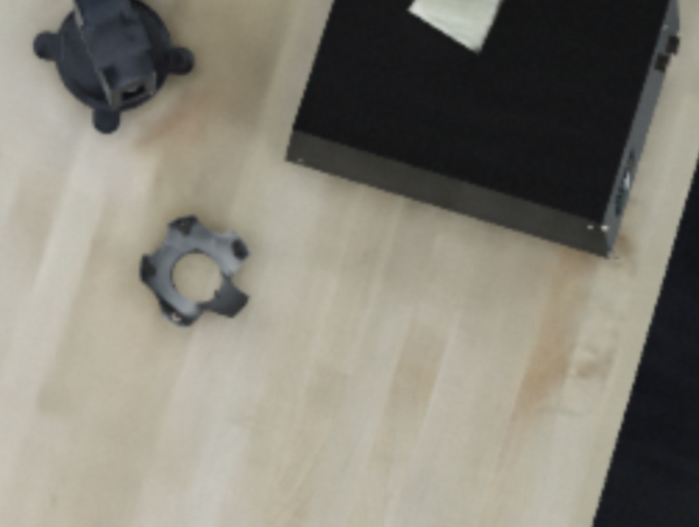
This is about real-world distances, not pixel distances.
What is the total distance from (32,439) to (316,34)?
1.669 ft

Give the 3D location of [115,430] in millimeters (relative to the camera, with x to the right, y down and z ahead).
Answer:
(-236, 169, 2300)

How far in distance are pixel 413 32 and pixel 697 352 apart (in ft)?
3.82

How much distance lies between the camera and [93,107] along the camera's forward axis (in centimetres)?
233.5

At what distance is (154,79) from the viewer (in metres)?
2.27

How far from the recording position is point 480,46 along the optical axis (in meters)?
2.23

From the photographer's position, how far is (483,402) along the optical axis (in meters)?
2.34

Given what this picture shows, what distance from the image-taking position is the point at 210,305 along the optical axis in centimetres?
232.1

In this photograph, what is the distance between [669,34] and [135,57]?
21.32 inches

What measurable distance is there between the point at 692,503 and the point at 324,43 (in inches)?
49.22

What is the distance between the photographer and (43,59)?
7.699 feet

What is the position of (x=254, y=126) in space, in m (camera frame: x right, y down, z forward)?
(-0.097, -0.140, 2.355)

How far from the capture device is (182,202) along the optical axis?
7.671 ft

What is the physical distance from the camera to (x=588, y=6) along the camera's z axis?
7.372 feet
